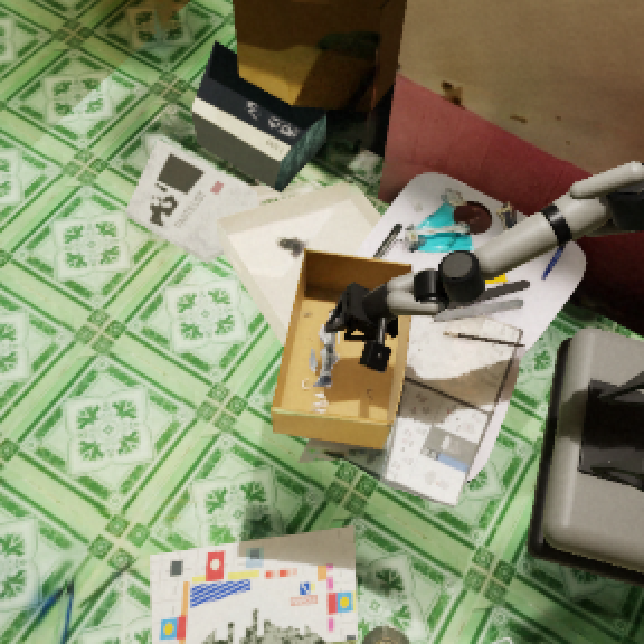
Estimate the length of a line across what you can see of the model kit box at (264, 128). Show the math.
Actual span: about 31.1 cm
Edge pixels: (199, 87), (311, 158)
Span in the image = sqrt((311 - 199)^2 + (158 - 87)^2) = 133 px
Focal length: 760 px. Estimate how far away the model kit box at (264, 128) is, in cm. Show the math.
Depth = focal length * actual span / span in the image = 760 * 31.1 / 133 = 177.7 cm
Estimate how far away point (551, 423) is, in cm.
159.2
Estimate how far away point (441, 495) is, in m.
1.28
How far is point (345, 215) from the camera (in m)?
1.84
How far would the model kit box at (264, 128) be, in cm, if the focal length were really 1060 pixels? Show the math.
Depth = focal length * actual span / span in the image = 1060 * 31.1 / 133 = 247.9 cm
